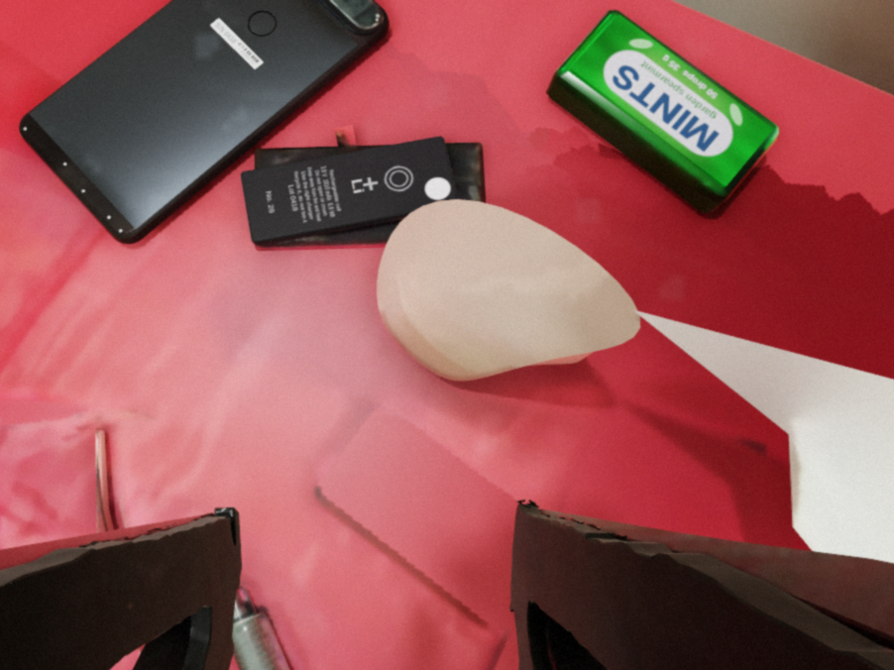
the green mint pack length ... 8.9cm
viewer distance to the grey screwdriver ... 22.0cm
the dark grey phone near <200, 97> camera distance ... 26.2cm
